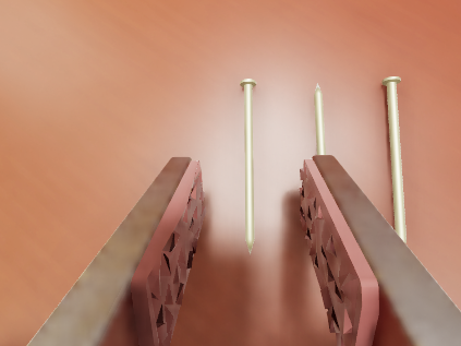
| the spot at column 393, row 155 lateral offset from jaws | Right: 0.05m |
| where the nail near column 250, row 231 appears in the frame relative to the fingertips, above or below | Below |
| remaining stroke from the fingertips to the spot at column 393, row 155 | 0.03m |
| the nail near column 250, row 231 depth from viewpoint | 0.09m |
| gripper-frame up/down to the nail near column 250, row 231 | Down: 0.02m |
